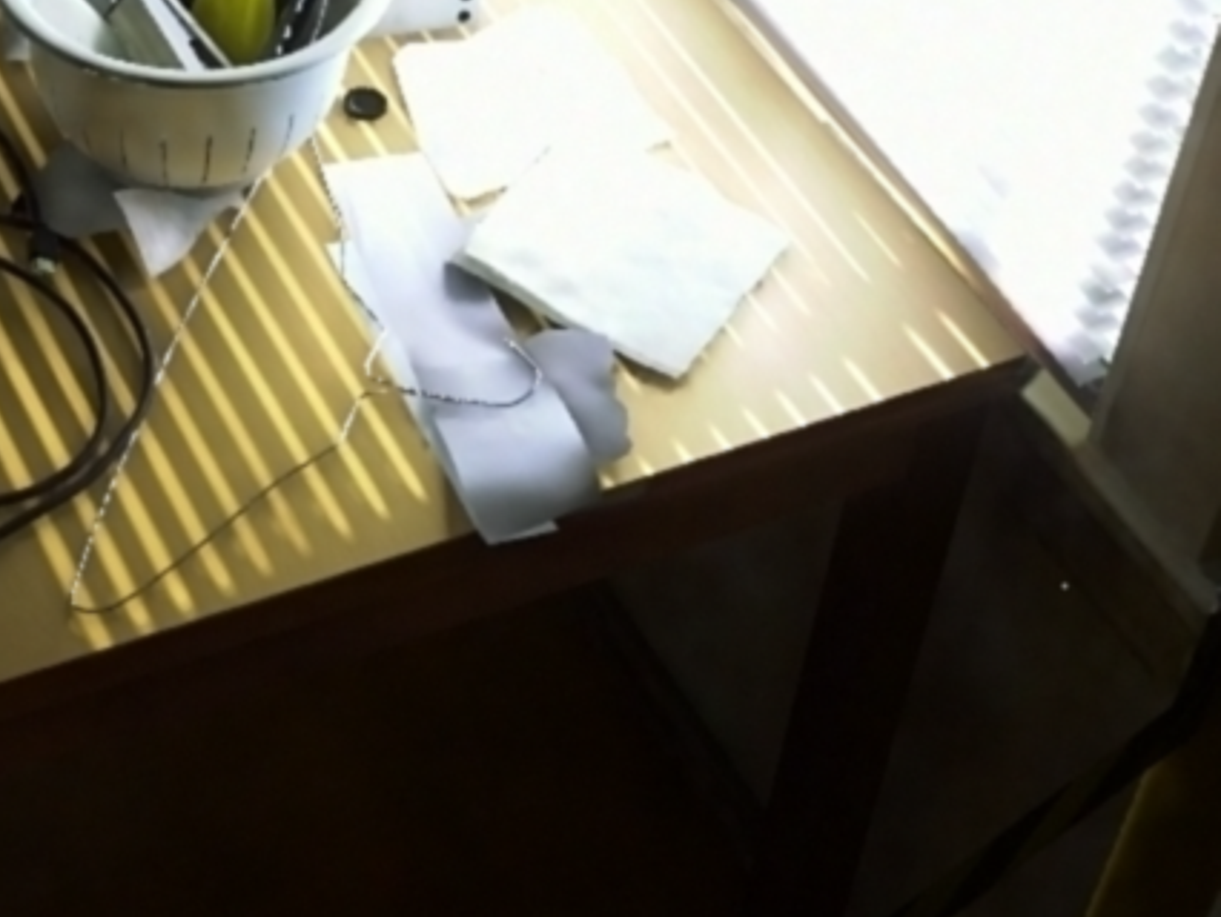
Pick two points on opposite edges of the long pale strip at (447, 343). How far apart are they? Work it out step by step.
Physical span ~ 8.3 cm
Edges: (392, 375), (501, 314)
Apparent span = sqrt((501 - 392)**2 + (375 - 314)**2) = 125 px
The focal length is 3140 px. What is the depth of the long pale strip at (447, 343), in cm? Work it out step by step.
Depth = focal length * physical span / apparent span = 3140 * 8.3 / 125 = 208.5 cm
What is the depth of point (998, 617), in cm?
220.3
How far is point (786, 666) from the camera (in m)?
2.508
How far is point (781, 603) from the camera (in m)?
2.492
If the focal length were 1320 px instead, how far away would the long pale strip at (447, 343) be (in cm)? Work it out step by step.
Depth = focal length * physical span / apparent span = 1320 * 8.3 / 125 = 87.6 cm
